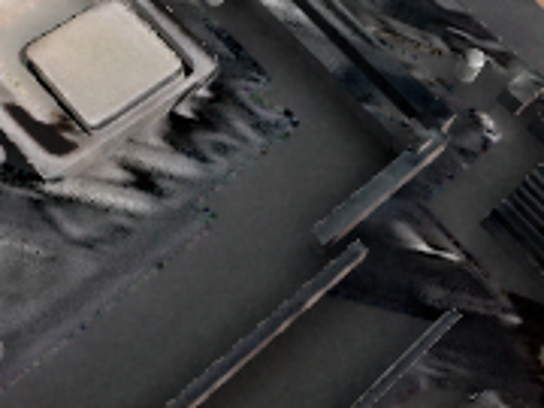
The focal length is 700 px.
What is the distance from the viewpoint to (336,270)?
16.3 centimetres

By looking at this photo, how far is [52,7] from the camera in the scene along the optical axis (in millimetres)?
189

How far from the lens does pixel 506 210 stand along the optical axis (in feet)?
0.570

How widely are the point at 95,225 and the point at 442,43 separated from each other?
106 millimetres

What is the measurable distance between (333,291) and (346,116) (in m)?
0.048

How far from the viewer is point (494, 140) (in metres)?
0.185

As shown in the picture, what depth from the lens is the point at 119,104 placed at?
17.6cm

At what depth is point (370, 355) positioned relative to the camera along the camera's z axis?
0.166m

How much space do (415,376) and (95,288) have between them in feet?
0.254

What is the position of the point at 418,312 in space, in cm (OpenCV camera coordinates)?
(3.6, 2.7, 16.9)

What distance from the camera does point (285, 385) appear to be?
16.4cm

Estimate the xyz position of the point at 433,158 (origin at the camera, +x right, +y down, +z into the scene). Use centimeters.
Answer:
(4.4, -1.2, 18.3)

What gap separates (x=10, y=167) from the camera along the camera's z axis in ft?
0.592

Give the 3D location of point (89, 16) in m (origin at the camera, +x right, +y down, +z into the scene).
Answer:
(-0.045, -0.048, 0.184)

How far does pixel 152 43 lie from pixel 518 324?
0.379ft

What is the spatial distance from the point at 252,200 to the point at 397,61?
54 mm

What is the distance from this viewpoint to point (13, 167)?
180 mm
